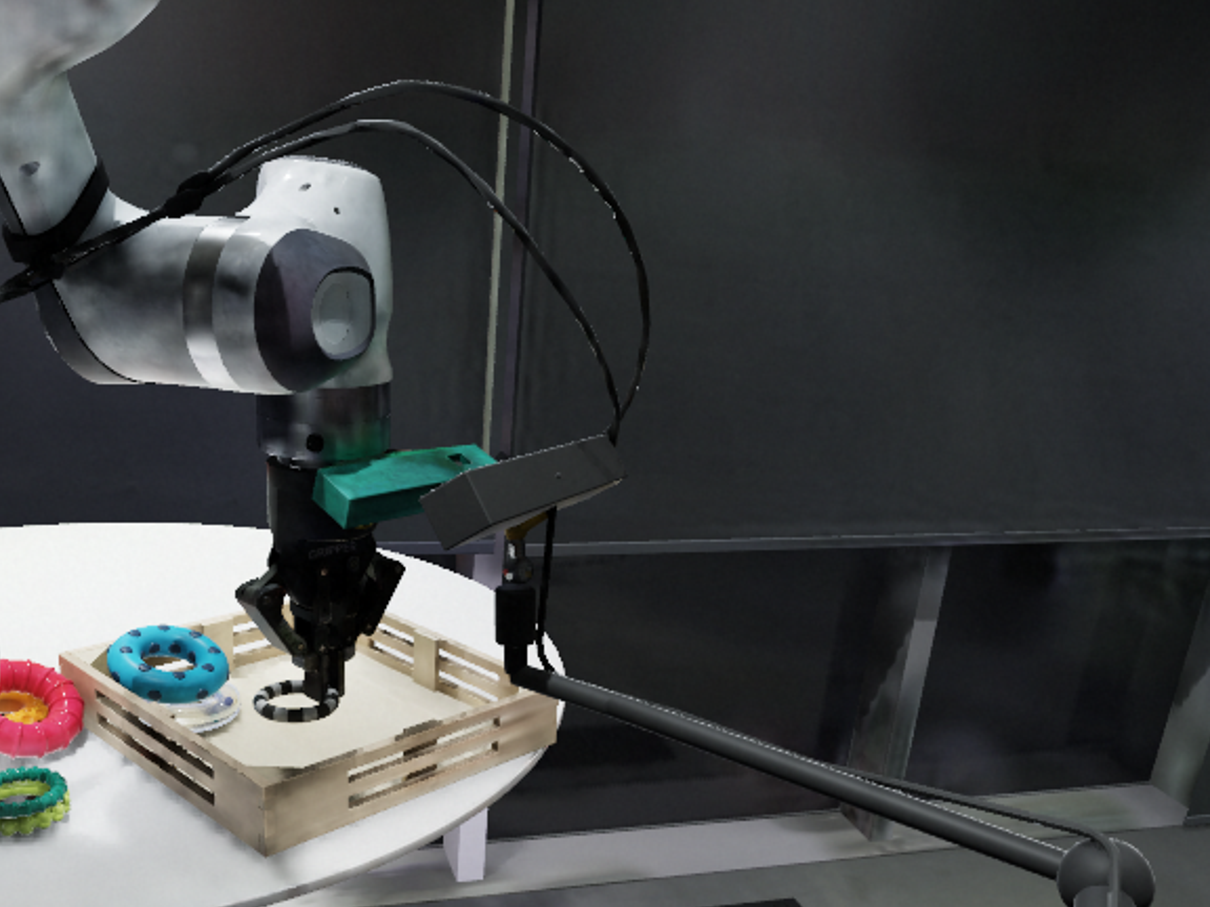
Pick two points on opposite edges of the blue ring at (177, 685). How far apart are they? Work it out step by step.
True span ≈ 9.5 cm
Opposite edges: (107, 664), (228, 664)
Apparent span = 228 − 107 = 121 px
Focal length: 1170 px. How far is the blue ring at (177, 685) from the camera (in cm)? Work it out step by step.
Distance = focal length × true span / apparent span = 1170 × 9.5 / 121 = 91.9 cm
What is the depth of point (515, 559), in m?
0.66
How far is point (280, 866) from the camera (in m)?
0.78
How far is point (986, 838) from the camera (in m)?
0.52
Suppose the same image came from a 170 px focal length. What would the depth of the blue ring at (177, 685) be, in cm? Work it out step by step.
Distance = focal length × true span / apparent span = 170 × 9.5 / 121 = 13.3 cm
